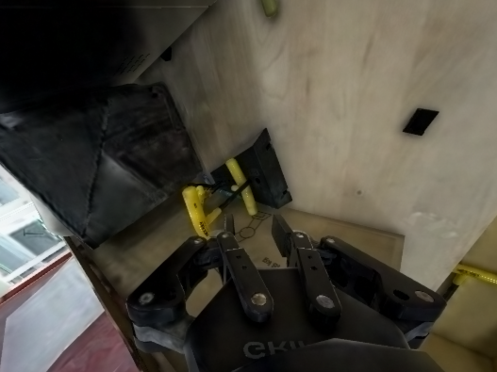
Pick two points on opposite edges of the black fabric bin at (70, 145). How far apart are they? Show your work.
Physical size ≈ 32.5 cm
Opposite edges: (23, 186), (166, 84)
Size in pixels = √((166 - 23)² + (186 - 84)²) = 176 px
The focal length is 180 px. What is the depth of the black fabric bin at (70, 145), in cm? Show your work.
Distance from the camera = focal length × physical size / size in pixels = 180 × 32.5 / 176 = 33.2 cm
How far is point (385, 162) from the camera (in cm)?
24.0
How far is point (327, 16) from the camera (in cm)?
19.6
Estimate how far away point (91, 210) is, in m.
0.335
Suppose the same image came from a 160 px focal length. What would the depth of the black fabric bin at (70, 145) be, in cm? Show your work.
Distance from the camera = focal length × physical size / size in pixels = 160 × 32.5 / 176 = 29.5 cm
